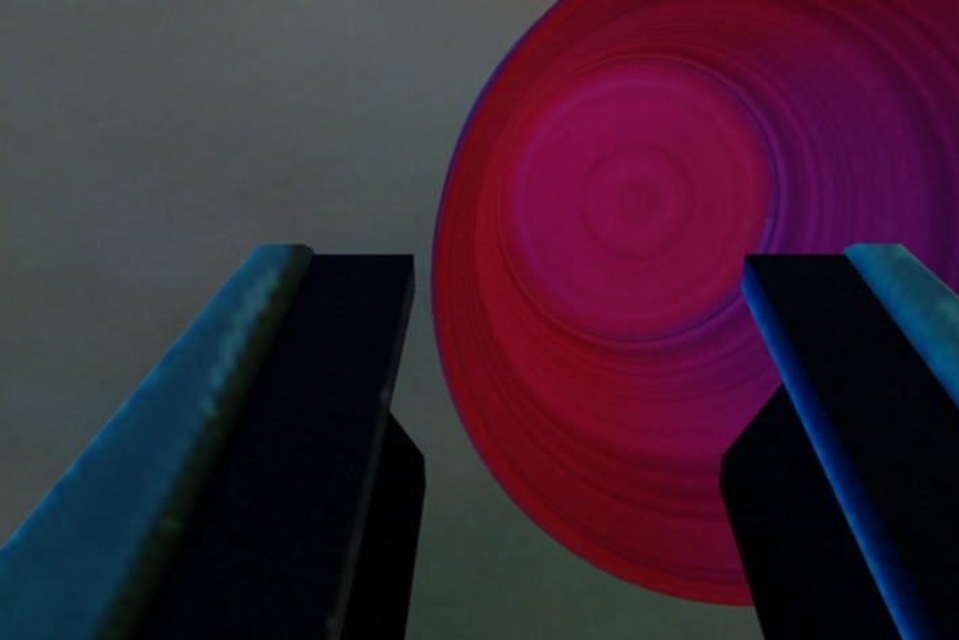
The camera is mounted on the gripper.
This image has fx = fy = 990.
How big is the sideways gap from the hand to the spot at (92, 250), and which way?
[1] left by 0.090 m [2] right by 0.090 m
[1]
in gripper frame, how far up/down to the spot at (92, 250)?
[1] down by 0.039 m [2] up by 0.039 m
[1]
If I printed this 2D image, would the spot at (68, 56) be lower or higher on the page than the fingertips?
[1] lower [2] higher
[2]
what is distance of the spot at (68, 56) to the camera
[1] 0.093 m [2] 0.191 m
[2]
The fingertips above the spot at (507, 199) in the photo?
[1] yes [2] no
[2]
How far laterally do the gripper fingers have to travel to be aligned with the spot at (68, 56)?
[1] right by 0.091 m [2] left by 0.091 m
[2]
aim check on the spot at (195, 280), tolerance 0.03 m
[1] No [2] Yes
[1]
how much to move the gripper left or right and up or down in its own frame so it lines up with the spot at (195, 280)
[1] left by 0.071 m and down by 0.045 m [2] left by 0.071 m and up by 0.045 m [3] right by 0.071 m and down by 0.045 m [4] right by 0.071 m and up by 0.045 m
[1]
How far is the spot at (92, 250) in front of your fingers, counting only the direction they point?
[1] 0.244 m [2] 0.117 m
[2]
